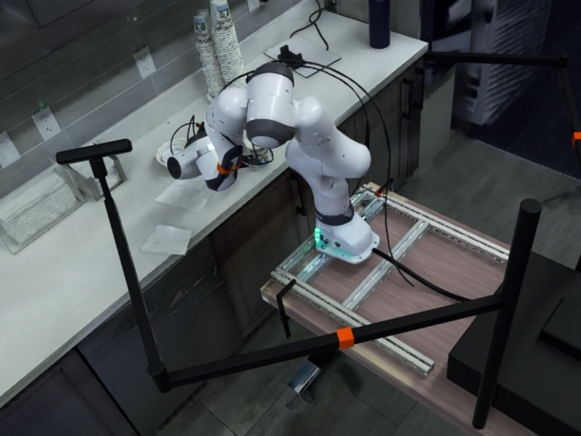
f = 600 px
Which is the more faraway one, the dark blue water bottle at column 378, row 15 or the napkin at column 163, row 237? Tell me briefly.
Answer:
The dark blue water bottle is more distant.
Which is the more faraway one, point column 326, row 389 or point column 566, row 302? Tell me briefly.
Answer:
Point column 326, row 389 is more distant.
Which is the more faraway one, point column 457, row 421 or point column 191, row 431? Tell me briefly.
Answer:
Point column 191, row 431 is more distant.
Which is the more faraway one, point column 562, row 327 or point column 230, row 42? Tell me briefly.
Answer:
Point column 230, row 42 is more distant.
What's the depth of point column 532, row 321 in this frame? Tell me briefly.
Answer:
1.59 metres or so.
